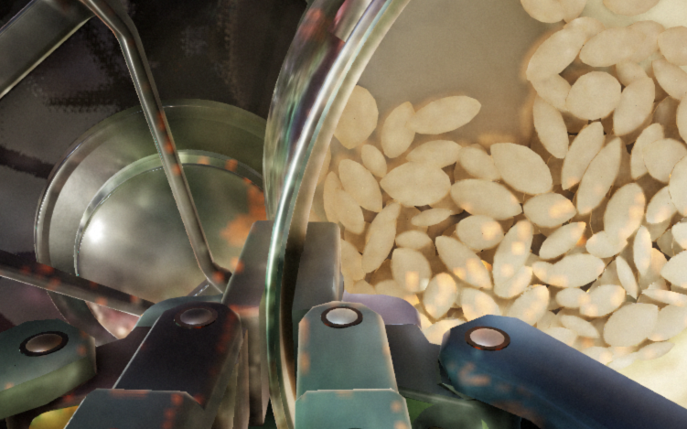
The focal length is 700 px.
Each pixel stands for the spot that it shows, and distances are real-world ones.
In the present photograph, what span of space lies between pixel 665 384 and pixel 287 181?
0.172m

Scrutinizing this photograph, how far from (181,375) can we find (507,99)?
0.150 m

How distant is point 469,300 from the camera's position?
0.217 metres

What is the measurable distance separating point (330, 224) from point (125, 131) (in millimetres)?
172

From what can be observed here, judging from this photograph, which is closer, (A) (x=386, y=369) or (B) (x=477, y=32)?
(A) (x=386, y=369)

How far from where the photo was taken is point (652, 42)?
0.208 m

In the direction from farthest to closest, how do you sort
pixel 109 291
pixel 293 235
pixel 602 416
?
pixel 109 291 > pixel 293 235 > pixel 602 416

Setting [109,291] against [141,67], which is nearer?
[141,67]

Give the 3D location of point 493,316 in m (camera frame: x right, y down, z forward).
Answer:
(0.020, 0.014, 0.095)

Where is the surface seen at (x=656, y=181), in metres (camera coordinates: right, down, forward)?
(0.098, -0.010, 0.219)

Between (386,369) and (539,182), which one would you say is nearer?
(386,369)

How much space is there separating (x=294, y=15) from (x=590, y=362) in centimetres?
22.7

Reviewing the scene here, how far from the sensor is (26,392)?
0.084 m

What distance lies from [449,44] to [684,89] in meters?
0.077

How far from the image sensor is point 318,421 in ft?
0.225

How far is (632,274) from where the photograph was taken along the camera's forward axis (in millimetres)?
220

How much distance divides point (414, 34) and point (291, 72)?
4.8cm

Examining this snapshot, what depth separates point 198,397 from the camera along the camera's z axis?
0.079m

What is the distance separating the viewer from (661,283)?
0.225 meters

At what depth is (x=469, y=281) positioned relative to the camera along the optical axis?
0.216 meters

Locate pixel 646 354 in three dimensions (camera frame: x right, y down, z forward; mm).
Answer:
(99, 46, 229)

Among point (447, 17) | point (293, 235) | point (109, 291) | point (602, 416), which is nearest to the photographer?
point (602, 416)

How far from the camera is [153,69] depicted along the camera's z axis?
0.280 metres
